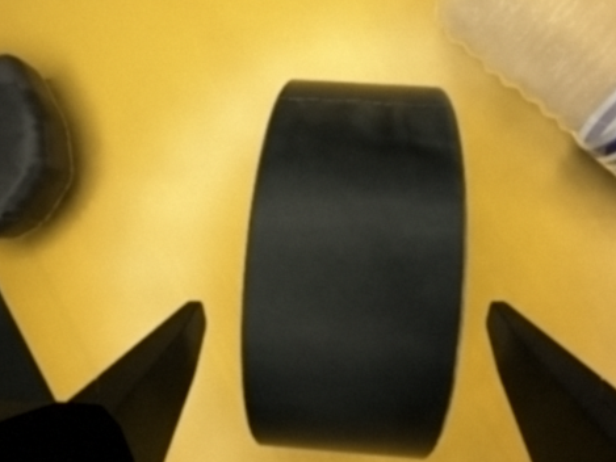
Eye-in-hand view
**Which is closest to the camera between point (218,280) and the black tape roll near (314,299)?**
the black tape roll near (314,299)

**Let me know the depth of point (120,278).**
approximately 226 millimeters

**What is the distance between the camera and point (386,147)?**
approximately 95 millimeters

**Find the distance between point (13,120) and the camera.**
approximately 202 millimeters

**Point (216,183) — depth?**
approximately 222 millimeters

